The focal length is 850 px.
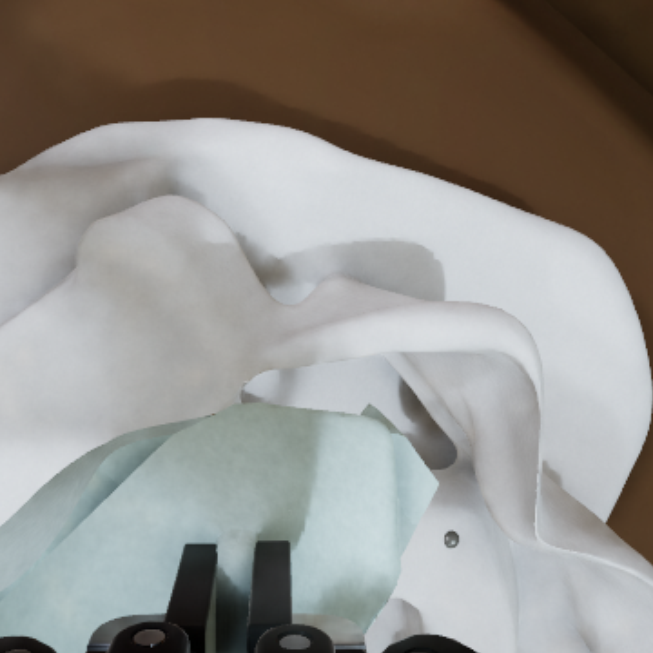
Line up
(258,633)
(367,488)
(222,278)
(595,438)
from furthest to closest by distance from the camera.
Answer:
1. (595,438)
2. (222,278)
3. (367,488)
4. (258,633)

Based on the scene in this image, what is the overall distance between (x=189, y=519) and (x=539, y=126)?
1.193 feet

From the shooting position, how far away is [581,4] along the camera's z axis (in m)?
0.476

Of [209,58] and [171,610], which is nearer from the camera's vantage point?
[171,610]

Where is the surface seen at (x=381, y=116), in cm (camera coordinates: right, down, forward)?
(2.9, -11.2, 45.2)

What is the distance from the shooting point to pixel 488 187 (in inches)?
17.92

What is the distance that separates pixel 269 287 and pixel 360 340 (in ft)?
0.255

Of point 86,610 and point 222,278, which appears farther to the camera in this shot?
point 222,278

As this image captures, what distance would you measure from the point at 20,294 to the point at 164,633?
0.227m

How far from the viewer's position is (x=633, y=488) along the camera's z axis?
0.439 m

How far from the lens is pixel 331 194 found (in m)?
0.351

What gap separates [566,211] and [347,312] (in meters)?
0.197

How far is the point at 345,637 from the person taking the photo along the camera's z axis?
0.139 metres

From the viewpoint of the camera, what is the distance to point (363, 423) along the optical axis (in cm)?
20.9

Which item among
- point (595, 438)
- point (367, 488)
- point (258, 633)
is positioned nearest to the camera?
point (258, 633)

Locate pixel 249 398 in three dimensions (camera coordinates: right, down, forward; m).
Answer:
(-0.034, 0.031, 0.370)

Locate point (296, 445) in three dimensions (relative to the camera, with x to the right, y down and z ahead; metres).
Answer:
(-0.007, 0.028, 0.199)

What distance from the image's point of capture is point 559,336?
399 mm

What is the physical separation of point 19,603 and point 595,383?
298mm

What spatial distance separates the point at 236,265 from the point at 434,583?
14.6 centimetres

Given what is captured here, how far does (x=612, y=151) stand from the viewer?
0.475 m

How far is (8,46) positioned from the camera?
433 millimetres

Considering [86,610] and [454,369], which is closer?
[86,610]
